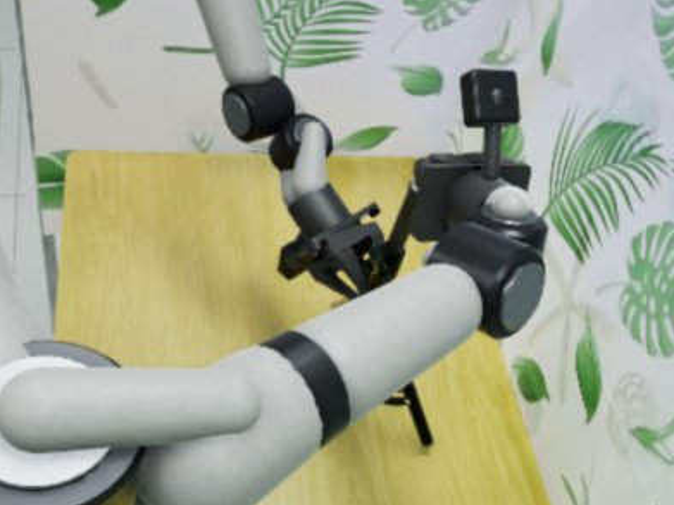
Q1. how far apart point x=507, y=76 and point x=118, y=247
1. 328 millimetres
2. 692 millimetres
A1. 2

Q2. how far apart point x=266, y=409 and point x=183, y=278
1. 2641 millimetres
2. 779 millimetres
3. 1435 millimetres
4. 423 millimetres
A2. 2

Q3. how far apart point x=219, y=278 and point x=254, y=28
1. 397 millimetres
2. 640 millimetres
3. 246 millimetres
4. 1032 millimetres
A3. 1

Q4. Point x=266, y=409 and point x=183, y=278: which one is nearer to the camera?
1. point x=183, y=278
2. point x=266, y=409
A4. 2

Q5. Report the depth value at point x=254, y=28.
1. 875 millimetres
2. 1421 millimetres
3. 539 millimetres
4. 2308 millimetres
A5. 1

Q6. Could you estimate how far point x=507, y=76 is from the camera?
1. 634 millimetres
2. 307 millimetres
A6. 1

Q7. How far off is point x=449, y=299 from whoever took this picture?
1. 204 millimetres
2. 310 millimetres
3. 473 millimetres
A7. 3

